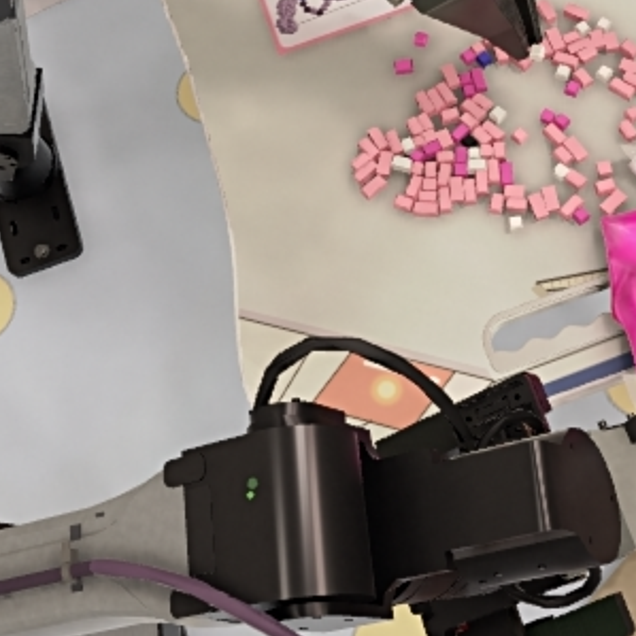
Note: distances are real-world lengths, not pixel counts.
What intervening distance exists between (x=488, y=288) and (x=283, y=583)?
14.54 inches

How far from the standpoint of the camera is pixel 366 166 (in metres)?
0.874

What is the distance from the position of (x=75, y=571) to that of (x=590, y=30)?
0.524m

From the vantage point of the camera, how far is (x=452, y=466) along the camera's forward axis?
552mm

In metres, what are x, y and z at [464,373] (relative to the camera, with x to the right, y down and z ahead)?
(0.091, 0.034, 0.831)

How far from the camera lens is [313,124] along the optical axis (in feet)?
2.949

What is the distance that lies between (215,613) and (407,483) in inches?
3.72

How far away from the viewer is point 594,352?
823mm

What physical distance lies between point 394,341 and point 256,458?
12.56 inches

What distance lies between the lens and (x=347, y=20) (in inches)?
36.10

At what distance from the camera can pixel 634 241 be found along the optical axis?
81.7 centimetres

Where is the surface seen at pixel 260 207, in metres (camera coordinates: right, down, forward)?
(-0.038, -0.074, 0.885)

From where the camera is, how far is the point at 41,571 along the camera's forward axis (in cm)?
58.3

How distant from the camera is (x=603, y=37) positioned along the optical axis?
0.879 metres

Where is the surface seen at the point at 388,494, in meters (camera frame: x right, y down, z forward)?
(0.029, 0.073, 0.567)

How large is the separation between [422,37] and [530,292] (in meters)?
0.196

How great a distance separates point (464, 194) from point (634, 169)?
0.110 meters

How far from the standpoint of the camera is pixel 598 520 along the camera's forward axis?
0.560 metres
